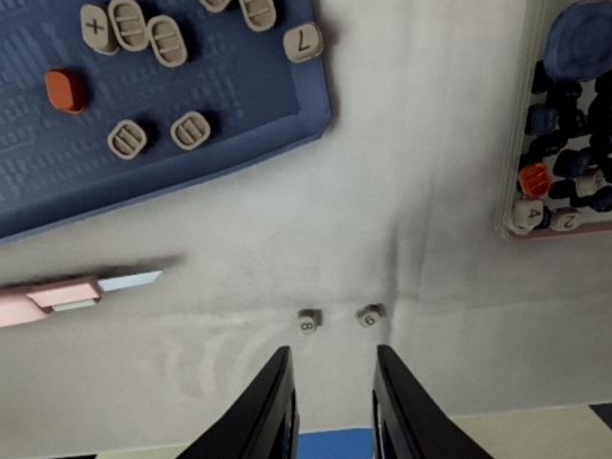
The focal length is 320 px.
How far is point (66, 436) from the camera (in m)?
0.154
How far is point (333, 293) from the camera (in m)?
0.131
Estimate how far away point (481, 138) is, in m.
0.110
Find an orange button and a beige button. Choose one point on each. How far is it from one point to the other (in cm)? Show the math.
Orange button: at (58, 81), depth: about 8.8 cm
Beige button: at (301, 40), depth: about 8.7 cm
Offset across the image: about 6.8 cm
Depth offset = 8.8 - 8.7 = 0.1 cm
Total distance = sqrt(offset across the image^2 + depth offset^2) = sqrt(6.8^2 + 0.1^2) = 6.8 cm
